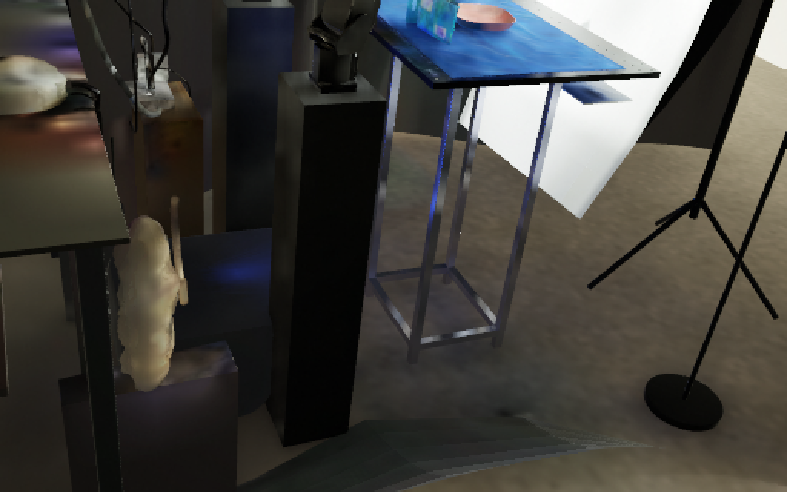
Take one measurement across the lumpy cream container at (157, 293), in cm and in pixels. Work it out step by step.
Physical size ≈ 10.1 cm
Opposite edges: (118, 296), (187, 292)
Apparent size = √((187 - 118)² + (296 - 292)²) = 69 px
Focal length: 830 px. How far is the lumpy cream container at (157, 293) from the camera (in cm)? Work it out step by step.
Distance = focal length · physical size / apparent size = 830 · 10.1 / 69 = 121.5 cm
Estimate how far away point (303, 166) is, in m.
1.36
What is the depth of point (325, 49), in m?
1.32
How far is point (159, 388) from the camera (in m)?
1.36
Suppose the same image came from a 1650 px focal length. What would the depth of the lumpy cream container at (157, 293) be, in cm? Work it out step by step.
Distance = focal length · physical size / apparent size = 1650 · 10.1 / 69 = 241.5 cm
